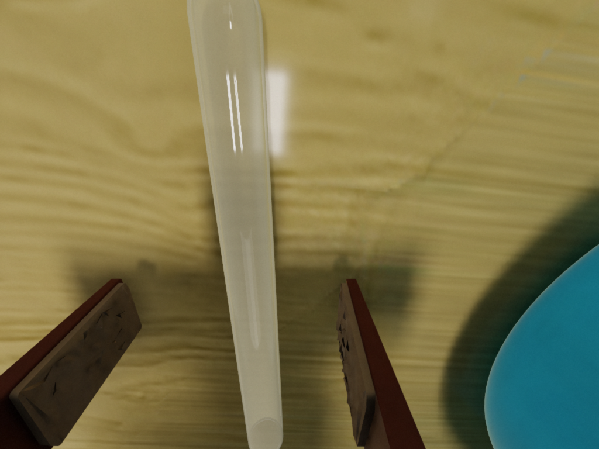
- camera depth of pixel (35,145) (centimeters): 8.8
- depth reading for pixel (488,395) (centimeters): 13.1
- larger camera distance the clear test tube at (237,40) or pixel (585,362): pixel (585,362)
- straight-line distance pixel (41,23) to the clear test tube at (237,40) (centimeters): 6.3
